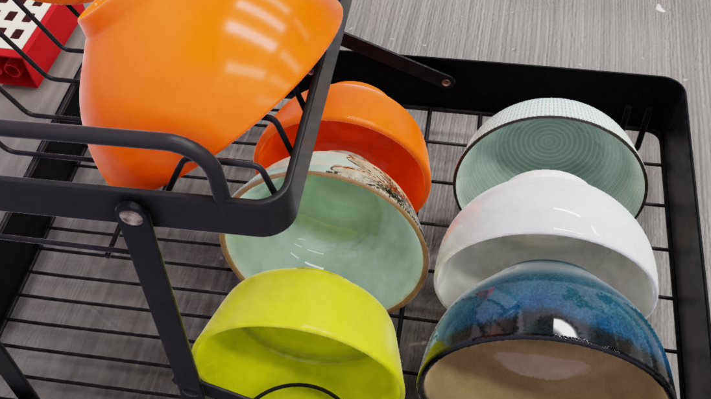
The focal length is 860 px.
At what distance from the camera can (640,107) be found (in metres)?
0.579

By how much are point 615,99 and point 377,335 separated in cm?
26.4

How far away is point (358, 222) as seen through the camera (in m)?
0.533

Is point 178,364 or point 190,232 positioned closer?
point 178,364

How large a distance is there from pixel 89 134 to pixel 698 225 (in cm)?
35.3

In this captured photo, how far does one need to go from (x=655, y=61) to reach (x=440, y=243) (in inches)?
9.59

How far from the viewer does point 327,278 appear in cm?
43.0

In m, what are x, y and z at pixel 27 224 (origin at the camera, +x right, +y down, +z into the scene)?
(-0.206, 0.016, 0.534)

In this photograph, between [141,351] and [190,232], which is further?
[190,232]

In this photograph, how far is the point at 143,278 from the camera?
0.319 metres

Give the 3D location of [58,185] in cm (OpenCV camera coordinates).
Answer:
(-10.0, -0.5, 28.6)

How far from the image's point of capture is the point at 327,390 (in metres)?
0.478

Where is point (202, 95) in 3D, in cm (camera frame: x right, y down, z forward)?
(-5.0, -3.4, 27.8)

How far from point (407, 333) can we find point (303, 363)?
0.233ft

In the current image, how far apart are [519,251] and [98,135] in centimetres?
31.9

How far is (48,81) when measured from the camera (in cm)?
68.1

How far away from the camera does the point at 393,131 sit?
0.490m

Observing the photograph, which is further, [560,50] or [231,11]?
[560,50]

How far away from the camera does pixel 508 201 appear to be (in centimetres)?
43.8

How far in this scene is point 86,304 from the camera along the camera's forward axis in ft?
1.707

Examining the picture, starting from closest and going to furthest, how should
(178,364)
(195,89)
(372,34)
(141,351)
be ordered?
(195,89)
(178,364)
(141,351)
(372,34)

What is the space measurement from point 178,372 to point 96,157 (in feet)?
0.393

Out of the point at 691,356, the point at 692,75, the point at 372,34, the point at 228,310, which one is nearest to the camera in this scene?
the point at 228,310
